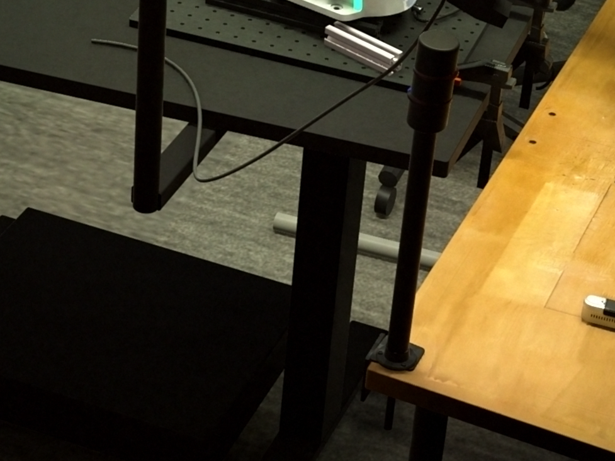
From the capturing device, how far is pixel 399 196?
3.994 m

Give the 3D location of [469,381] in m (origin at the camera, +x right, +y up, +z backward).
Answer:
(0.181, -0.169, -2.344)

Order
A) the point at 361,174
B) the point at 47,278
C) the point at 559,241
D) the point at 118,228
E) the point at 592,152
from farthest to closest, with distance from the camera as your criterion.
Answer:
the point at 118,228
the point at 47,278
the point at 361,174
the point at 592,152
the point at 559,241

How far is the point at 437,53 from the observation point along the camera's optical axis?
83.12 inches

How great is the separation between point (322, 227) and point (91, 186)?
40.65 inches

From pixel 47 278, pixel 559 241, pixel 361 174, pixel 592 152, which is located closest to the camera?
pixel 559 241

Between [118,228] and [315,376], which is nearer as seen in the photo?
[315,376]

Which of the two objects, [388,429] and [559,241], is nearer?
[388,429]

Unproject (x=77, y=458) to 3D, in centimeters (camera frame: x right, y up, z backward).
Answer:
(-36.5, -36.0, -331.4)

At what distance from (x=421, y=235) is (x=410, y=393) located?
0.196 metres

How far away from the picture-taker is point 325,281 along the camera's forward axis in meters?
3.057

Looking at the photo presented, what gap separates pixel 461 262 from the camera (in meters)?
2.530

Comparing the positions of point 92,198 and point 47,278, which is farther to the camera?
point 92,198

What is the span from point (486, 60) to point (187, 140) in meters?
0.401

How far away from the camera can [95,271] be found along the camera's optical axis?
338.8 centimetres

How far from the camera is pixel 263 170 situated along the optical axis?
4.032m

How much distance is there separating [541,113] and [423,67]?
2.404 ft

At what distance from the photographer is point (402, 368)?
2344 millimetres

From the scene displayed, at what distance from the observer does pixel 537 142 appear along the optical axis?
277.0cm

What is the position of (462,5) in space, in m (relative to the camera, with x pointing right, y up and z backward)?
(0.164, 0.239, -2.217)

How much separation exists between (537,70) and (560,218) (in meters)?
0.363

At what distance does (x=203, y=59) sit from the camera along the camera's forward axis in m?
2.744

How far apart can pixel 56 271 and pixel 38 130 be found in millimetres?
768
